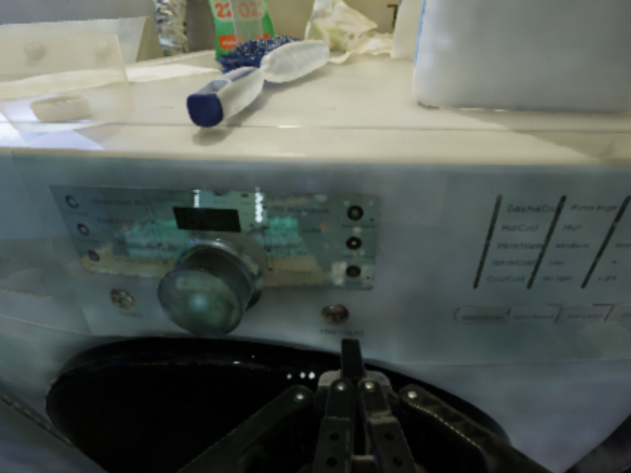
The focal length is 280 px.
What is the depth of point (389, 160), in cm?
14.5
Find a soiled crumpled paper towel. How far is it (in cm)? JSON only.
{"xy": [342, 30], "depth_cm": 53.0}
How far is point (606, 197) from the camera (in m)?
0.144
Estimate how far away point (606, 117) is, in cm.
18.4
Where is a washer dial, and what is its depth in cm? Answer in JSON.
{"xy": [214, 280], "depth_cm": 15.0}
